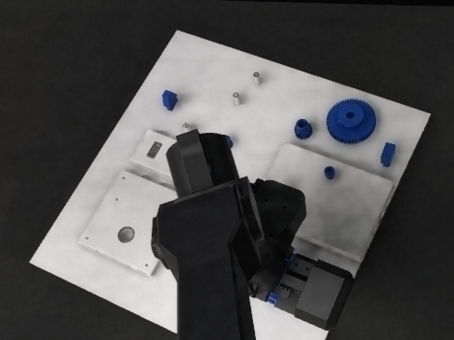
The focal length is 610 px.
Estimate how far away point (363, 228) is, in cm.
71.6
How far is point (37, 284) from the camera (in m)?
0.766
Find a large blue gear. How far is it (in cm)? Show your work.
Location: (361, 122)
Opposite edges: (326, 121), (375, 121)
Span in pixels = 375 − 326 = 49 px
Real span ≈ 6.2 cm
Depth = focal length × real span / span in pixels = 610 × 6.2 / 49 = 77.2 cm
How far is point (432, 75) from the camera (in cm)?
80.2
